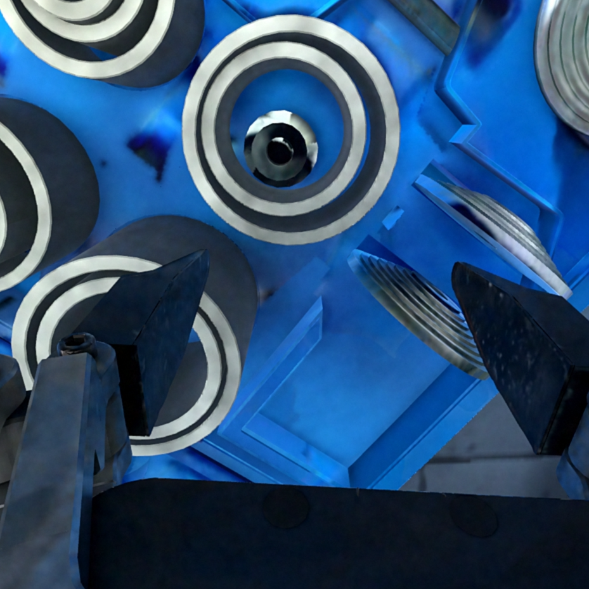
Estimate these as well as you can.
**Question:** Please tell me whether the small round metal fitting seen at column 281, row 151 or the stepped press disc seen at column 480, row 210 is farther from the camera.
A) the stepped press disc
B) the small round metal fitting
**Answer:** B

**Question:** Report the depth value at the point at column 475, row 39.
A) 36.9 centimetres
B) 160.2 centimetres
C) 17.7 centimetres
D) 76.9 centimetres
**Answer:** C

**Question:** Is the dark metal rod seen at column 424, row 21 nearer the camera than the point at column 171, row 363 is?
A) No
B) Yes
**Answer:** A

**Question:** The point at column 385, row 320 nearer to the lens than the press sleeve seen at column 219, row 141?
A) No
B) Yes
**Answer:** A

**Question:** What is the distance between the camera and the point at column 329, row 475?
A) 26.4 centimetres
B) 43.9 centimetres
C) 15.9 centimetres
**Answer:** A

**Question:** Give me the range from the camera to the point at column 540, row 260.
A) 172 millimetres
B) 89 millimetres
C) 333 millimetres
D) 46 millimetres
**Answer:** A

